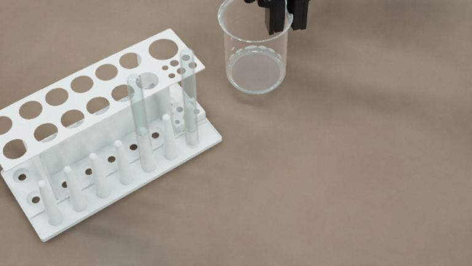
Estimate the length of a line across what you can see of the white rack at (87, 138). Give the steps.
True size ≈ 13.9 cm
Edges: (73, 73), (138, 188)
Size in pixels = sqrt((138 - 73)^2 + (188 - 73)^2) = 132 px
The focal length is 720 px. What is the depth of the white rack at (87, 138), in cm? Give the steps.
Distance = focal length * true size / size in pixels = 720 * 13.9 / 132 = 75.8 cm
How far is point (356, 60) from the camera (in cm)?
88.3
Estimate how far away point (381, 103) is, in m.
0.84
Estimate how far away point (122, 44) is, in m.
0.90
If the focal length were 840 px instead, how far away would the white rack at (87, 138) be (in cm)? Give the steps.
Distance = focal length * true size / size in pixels = 840 * 13.9 / 132 = 88.5 cm
